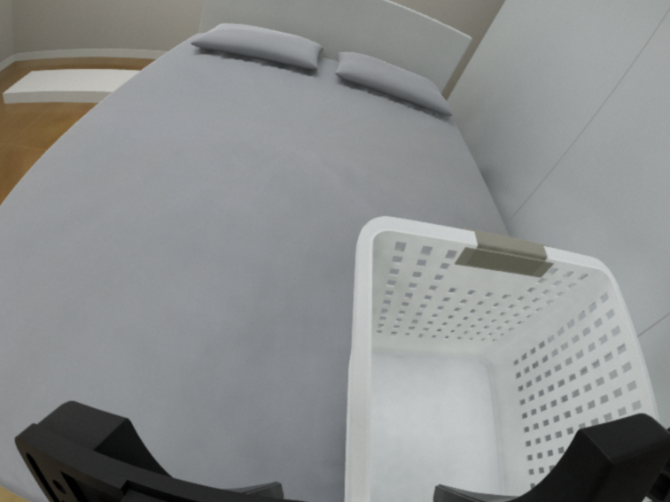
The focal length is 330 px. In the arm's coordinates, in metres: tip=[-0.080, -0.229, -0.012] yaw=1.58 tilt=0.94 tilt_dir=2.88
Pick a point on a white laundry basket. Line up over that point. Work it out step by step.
White laundry basket: pixel (406, 432)
Going straight down, the gripper lands at: (355, 493)
Gap right in the picture ≈ 0.138 m
Gap up in the picture ≈ 0.082 m
Picture right, in the arm's axes = (cos(yaw), sin(yaw)) = (cos(1.58), sin(1.58)) = (-0.009, 1.000)
Picture up, in the arm's axes = (-sin(yaw), cos(yaw)) = (-1.000, -0.009)
Move = gap right · picture right + gap up · picture up = 0.138 · (-0.009, 1.000) + 0.082 · (-1.000, -0.009) = (-0.083, 0.137) m
Goal = tip + move = (-0.080, -0.229) + (-0.083, 0.137) = (-0.163, -0.092) m
Length of the move = √((-0.083)² + 0.137²) = 0.160 m
Lined up before the move (within 0.02 m)? 0.160 ≥ 0.02, so no
